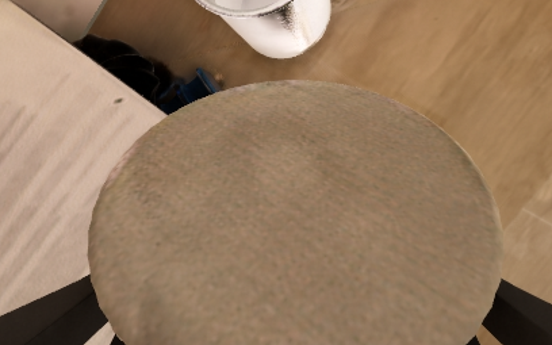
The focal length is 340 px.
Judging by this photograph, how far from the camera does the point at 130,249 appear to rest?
0.221ft

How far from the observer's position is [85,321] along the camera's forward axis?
73 mm

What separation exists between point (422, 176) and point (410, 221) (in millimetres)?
14

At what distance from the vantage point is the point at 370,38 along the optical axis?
0.256 metres

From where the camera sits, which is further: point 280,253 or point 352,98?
point 352,98

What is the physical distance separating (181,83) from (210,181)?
0.240m

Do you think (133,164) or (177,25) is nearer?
(133,164)

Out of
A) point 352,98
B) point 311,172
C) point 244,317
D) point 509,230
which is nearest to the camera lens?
point 244,317

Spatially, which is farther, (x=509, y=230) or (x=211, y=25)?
(x=211, y=25)

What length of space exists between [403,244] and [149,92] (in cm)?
25.8

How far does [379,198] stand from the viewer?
0.073 metres

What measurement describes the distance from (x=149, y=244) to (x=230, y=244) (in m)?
0.016

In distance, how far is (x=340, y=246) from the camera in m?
0.065

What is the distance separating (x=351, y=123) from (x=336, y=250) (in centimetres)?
4.0

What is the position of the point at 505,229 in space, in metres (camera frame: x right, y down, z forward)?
(0.164, 0.040, 0.235)

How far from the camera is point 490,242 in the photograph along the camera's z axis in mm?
64

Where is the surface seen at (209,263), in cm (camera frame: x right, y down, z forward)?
(-1.2, 1.7, 6.5)

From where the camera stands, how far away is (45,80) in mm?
219

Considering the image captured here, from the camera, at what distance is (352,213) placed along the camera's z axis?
2.79 inches

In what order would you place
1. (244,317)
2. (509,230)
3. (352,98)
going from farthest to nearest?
1. (509,230)
2. (352,98)
3. (244,317)

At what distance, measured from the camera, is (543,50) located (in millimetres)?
227

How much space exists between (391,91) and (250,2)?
0.133 meters

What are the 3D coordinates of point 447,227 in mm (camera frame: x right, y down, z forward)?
(35, 11, 67)
